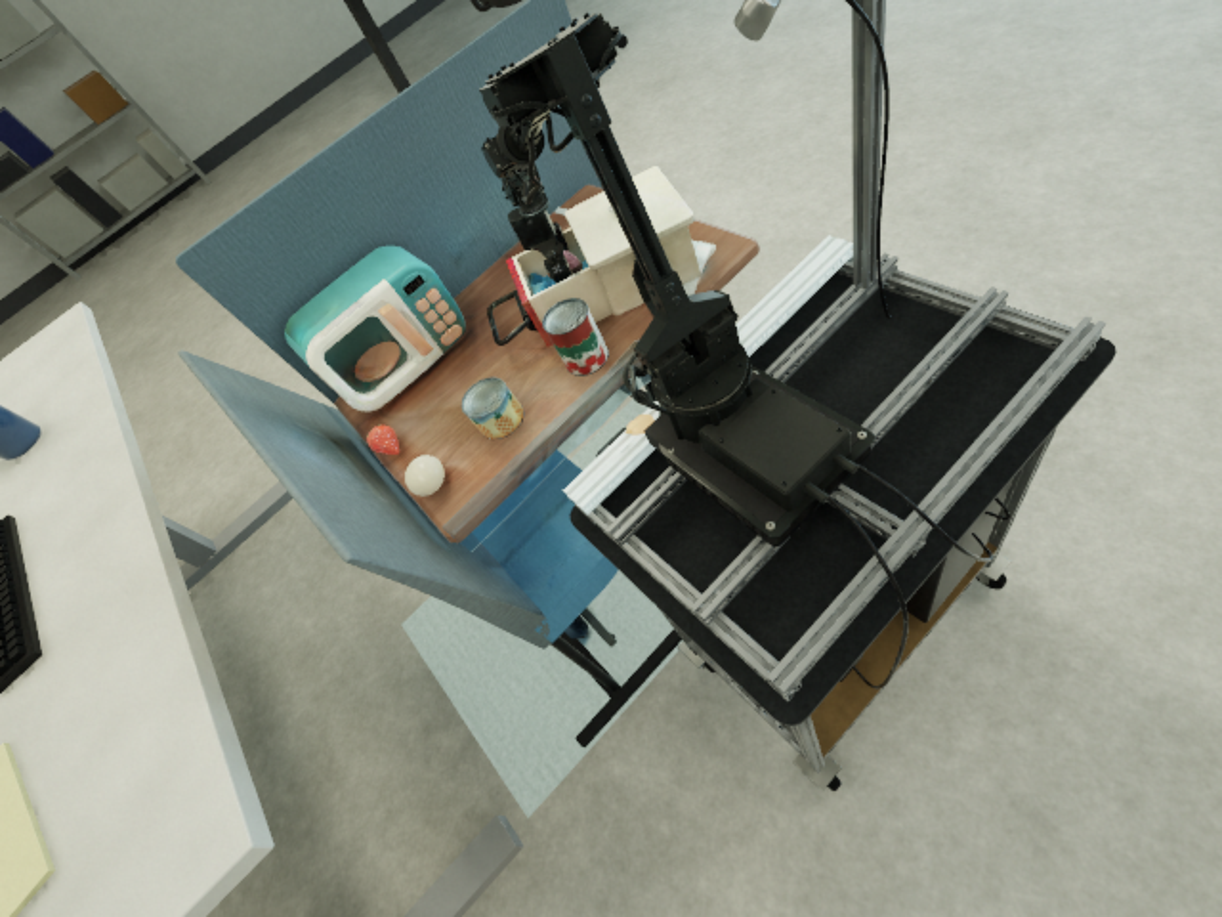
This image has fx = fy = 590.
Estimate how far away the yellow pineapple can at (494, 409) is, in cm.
77.4
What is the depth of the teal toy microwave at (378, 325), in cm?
81.8
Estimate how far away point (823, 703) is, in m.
0.933
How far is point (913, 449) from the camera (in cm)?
62.1
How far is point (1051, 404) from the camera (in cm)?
59.9
